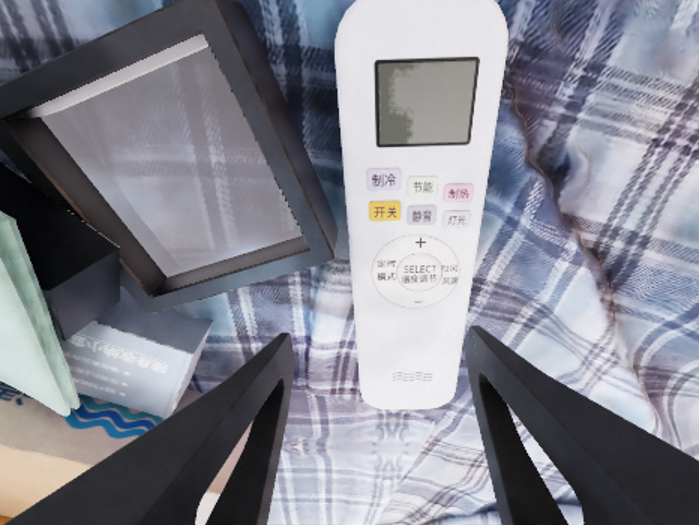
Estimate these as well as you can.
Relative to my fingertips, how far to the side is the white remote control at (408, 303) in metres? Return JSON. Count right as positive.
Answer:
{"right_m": 0.011}
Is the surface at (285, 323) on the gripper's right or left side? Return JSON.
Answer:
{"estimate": "left"}
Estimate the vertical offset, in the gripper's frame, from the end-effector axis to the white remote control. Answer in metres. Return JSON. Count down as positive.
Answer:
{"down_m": -0.008}
